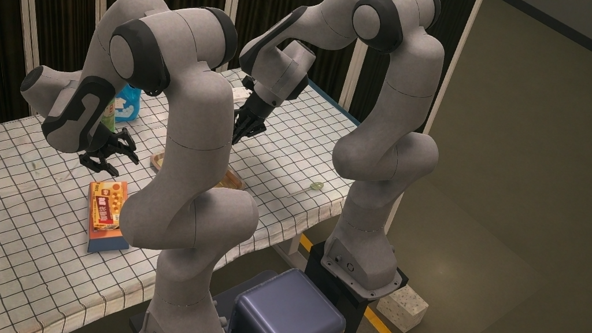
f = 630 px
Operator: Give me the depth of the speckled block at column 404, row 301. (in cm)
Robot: 239 centimetres.
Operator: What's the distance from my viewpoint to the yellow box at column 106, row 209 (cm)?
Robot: 153 centimetres.
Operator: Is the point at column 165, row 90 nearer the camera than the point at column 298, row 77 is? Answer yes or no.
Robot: Yes.
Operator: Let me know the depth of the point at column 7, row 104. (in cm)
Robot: 202 centimetres.
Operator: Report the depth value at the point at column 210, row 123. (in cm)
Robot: 99 centimetres.
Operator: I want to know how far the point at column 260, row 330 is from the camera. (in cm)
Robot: 141 centimetres.
